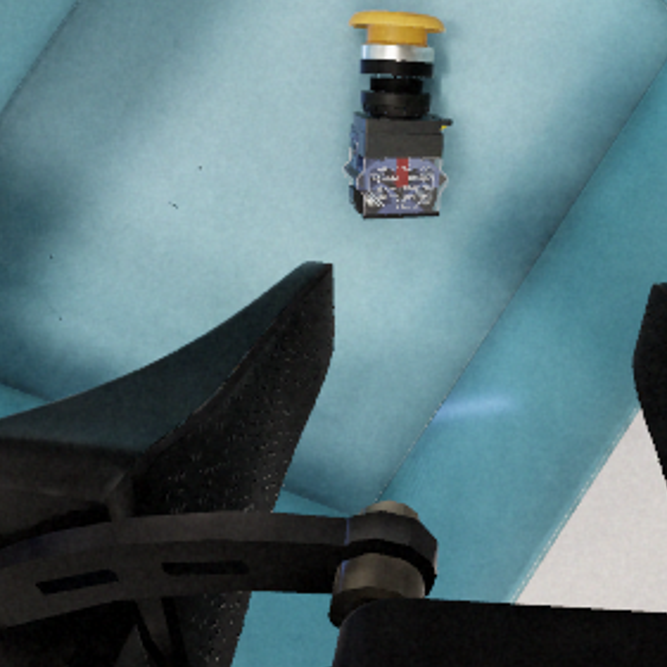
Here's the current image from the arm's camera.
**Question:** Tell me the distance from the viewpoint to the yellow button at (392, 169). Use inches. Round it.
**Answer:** 9 in

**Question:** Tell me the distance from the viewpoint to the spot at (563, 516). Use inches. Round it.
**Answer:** 8 in

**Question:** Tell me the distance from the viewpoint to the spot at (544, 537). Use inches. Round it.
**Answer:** 9 in

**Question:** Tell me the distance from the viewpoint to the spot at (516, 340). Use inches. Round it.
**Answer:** 11 in

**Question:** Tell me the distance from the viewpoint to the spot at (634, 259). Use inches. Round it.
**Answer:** 9 in

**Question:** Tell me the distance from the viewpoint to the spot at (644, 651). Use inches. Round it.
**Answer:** 1 in

